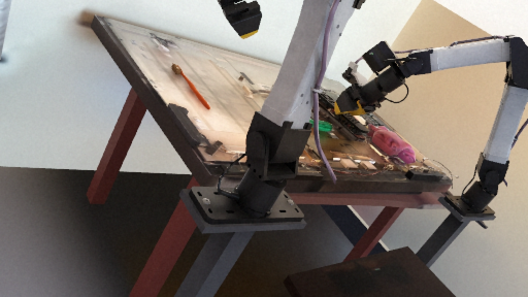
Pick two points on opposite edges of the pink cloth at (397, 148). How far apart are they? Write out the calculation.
Physical size: about 16.9 cm
Opposite edges: (368, 124), (414, 162)
Size in pixels = sqrt((414 - 368)^2 + (162 - 124)^2) = 60 px
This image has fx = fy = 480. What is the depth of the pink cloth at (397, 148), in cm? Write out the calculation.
Depth = focal length * physical size / size in pixels = 480 * 16.9 / 60 = 135.2 cm
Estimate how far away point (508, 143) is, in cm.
119.7
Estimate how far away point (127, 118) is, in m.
1.323
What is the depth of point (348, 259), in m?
1.863
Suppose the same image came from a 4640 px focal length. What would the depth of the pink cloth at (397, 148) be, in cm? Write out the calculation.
Depth = focal length * physical size / size in pixels = 4640 * 16.9 / 60 = 1306.9 cm
